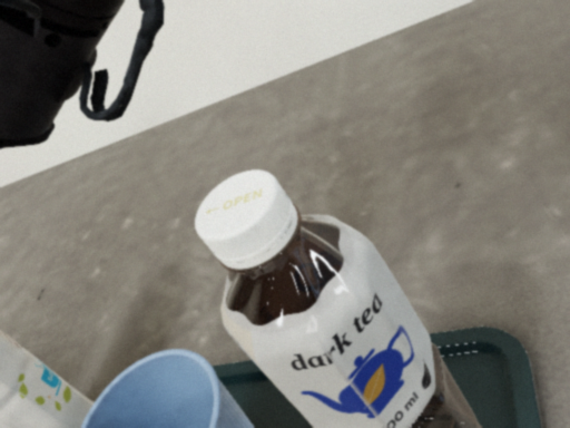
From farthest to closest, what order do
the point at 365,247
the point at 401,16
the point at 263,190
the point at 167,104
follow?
the point at 167,104
the point at 401,16
the point at 365,247
the point at 263,190

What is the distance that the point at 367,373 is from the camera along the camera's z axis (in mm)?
199

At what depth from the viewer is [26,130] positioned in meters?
0.239

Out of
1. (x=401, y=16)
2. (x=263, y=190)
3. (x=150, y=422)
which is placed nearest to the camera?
(x=263, y=190)

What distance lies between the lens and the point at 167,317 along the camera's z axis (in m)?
0.506

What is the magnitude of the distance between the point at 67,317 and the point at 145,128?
0.321m

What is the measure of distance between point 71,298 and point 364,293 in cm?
48.2

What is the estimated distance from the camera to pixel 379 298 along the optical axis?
0.639ft

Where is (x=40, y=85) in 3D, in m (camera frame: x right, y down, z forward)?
(-0.093, -0.049, 0.222)

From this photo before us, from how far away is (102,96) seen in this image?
0.238 metres

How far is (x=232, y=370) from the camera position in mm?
414

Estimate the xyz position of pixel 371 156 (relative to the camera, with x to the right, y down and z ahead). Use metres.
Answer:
(0.078, -0.052, 0.527)

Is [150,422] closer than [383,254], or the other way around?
[150,422]

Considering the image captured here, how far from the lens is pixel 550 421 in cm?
30.1

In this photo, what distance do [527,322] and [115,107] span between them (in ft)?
0.863

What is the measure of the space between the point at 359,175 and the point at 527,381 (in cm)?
24.7

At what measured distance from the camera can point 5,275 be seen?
2.308 feet

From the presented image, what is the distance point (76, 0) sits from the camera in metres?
0.198

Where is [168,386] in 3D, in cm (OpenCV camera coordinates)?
(-6.3, 9.4, 31.8)

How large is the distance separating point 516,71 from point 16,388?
0.464 metres

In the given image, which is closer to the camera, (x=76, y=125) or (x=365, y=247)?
(x=365, y=247)

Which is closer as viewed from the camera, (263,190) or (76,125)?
(263,190)

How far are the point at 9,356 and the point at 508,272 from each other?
323 mm
